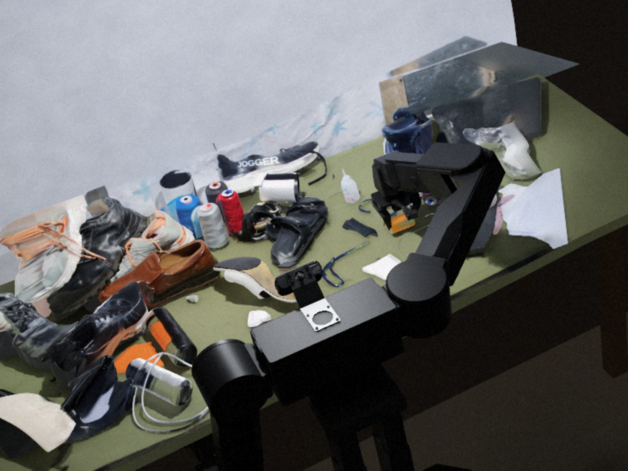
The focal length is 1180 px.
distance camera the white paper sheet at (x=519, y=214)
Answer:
2.84 m.
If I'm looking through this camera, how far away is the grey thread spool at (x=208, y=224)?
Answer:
2.92 m.
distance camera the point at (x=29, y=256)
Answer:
2.86 m.
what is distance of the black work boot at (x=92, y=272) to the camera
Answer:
2.81 m.
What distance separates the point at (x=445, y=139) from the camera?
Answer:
3.11 m.
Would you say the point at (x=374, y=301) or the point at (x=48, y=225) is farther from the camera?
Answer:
The point at (x=48, y=225).
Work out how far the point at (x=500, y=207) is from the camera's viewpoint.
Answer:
2.88 m.
